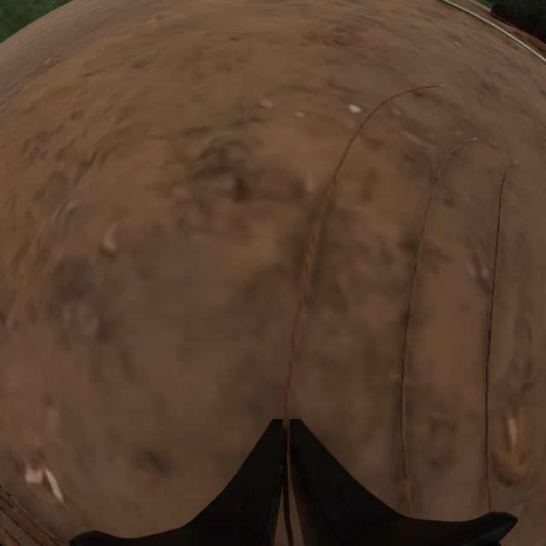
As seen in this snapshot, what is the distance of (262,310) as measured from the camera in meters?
0.14

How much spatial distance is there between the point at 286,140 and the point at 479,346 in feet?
0.66

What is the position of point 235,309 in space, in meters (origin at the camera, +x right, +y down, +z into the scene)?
(-0.020, 0.019, 0.143)

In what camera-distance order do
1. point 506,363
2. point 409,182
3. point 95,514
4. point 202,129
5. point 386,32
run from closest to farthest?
point 95,514 → point 506,363 → point 409,182 → point 202,129 → point 386,32

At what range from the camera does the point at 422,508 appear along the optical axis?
0.10 meters

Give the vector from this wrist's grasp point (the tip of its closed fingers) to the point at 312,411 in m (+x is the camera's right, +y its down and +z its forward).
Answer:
(0.015, 0.010, 0.032)

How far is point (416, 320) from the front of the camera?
139 millimetres

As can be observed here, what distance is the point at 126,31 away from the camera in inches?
13.82

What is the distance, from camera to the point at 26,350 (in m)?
0.13

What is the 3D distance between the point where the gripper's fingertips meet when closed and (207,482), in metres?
0.06

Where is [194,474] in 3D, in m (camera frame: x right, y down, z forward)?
(-0.039, 0.102, 0.109)

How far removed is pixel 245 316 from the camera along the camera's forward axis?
143mm

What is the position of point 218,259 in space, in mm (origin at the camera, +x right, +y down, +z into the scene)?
(-30, -7, 150)

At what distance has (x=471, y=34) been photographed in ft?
1.35

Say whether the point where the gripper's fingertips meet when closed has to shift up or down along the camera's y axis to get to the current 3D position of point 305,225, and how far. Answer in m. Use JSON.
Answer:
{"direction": "up", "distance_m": 0.087}

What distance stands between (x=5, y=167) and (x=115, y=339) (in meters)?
0.31

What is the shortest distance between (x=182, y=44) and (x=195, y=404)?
427 millimetres

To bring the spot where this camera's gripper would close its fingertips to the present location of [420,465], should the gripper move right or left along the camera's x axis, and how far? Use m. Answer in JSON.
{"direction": "right", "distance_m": 0.076}

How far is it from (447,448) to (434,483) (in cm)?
2.2

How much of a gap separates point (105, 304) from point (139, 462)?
0.09m

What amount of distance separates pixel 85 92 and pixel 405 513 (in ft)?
1.69

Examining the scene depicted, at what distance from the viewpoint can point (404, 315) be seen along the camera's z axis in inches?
5.49

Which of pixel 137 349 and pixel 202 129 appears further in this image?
pixel 202 129

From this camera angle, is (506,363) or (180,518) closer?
(180,518)

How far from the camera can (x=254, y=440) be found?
0.389 ft

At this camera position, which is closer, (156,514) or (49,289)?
(156,514)

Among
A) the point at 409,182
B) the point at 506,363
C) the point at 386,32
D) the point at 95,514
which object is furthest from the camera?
the point at 386,32
